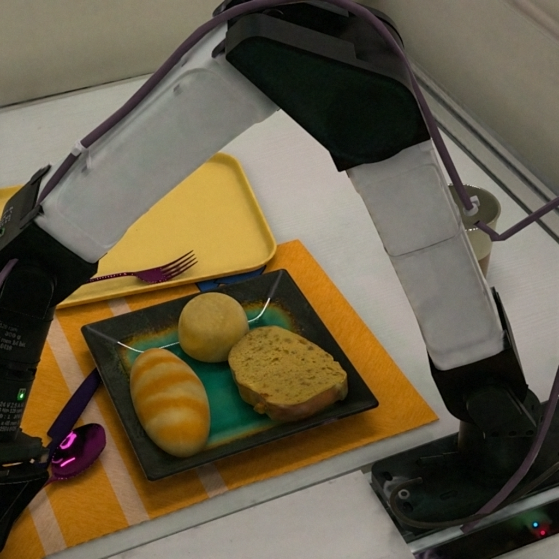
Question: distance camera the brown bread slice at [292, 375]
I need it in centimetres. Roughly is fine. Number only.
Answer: 102

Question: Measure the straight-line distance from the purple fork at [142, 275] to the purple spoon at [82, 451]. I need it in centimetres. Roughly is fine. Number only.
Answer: 23

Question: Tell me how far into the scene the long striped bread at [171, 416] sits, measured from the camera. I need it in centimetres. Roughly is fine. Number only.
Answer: 98

